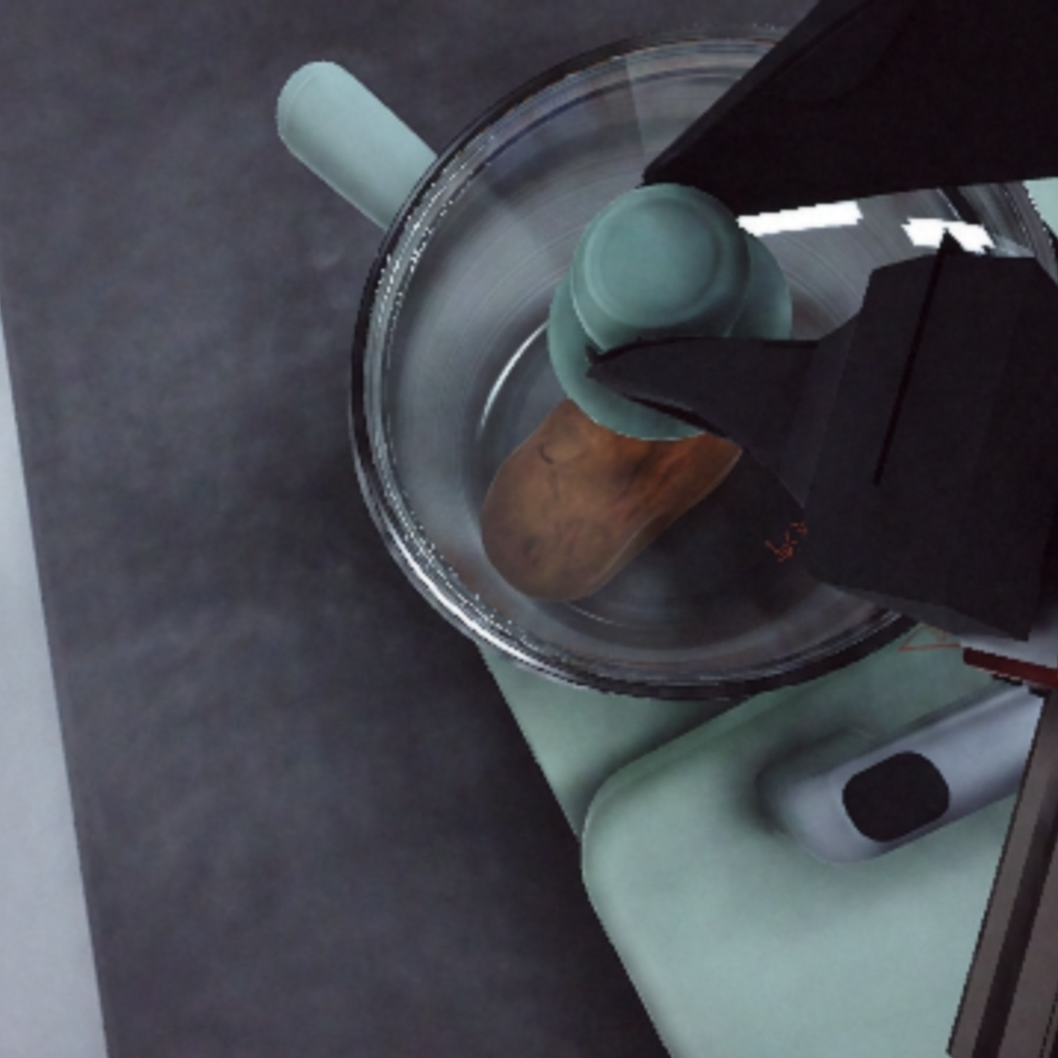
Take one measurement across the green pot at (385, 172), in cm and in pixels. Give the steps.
Physical span ~ 3.1 cm
Edge pixels: (319, 176), (383, 103)
Span in pixels = sqrt((383 - 319)**2 + (176 - 103)**2) = 97 px
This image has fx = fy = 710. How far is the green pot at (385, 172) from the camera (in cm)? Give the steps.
Distance from the camera = focal length * physical span / span in pixels = 710 * 3.1 / 97 = 22.7 cm
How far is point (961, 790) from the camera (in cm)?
16.3
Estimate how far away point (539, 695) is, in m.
0.26
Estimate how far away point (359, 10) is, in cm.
37.5
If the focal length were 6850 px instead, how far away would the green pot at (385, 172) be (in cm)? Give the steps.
Distance from the camera = focal length * physical span / span in pixels = 6850 * 3.1 / 97 = 218.9 cm
